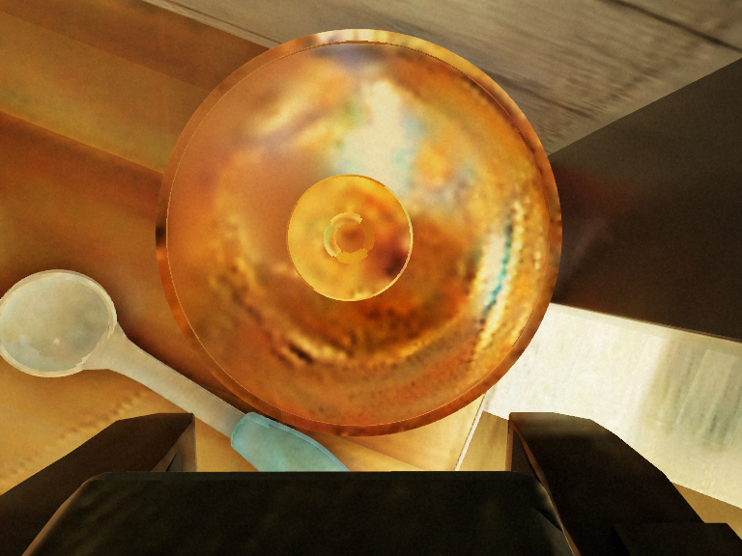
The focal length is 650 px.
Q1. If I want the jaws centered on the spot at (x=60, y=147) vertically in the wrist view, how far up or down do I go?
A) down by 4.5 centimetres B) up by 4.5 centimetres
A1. B

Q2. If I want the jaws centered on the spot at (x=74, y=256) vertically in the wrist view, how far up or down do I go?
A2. up by 1.0 centimetres

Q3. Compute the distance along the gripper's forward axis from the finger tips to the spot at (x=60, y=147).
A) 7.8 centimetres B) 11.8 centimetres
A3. B

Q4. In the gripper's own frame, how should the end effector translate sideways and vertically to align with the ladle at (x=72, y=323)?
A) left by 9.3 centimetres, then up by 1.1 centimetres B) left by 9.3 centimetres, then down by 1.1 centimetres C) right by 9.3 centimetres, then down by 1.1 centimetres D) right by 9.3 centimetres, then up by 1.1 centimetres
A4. B

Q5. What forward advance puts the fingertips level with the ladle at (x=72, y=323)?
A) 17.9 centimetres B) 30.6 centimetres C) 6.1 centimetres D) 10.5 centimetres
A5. D

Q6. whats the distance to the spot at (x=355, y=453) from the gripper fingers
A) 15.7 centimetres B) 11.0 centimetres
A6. B

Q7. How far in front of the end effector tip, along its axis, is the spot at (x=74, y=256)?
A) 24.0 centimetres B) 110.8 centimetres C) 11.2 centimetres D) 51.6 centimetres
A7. C

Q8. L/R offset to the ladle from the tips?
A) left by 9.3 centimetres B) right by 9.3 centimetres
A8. A

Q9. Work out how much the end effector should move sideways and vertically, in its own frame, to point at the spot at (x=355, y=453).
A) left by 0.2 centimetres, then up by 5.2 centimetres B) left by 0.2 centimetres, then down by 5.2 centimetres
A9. B

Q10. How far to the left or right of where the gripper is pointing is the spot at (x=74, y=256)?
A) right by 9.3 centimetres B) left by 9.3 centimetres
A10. B

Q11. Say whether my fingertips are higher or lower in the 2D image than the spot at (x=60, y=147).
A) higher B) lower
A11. B

